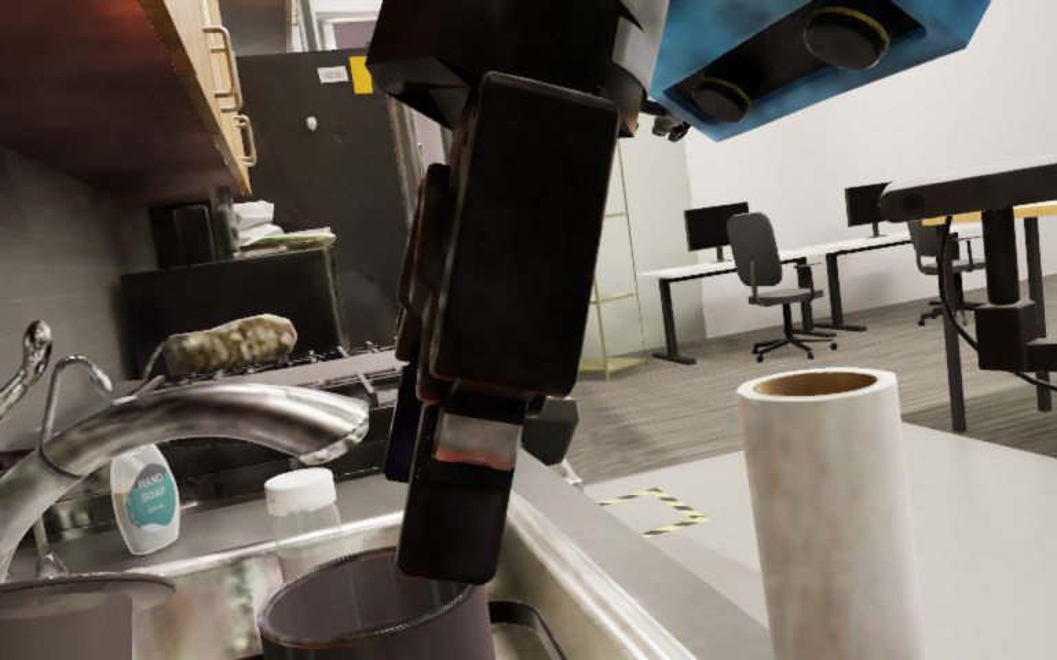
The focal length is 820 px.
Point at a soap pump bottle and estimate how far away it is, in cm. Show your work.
Position in the image: (139, 483)
Edges: (114, 510), (177, 489)
Apparent size = √((177 − 114)² + (510 − 489)²) = 66 px
Actual size ≈ 6.8 cm
Depth = focal length × actual size ÷ apparent size = 820 × 6.8 ÷ 66 = 84.5 cm
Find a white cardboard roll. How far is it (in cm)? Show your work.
Position in the image: (803, 473)
Edges: (754, 527), (910, 509)
Apparent size = √((910 − 754)² + (527 − 509)²) = 157 px
Actual size ≈ 5.1 cm
Depth = focal length × actual size ÷ apparent size = 820 × 5.1 ÷ 157 = 26.6 cm
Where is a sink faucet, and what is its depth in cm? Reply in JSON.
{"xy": [30, 490], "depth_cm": 49.1}
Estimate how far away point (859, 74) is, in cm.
22.2
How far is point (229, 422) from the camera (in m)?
0.49
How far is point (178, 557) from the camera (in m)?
0.83
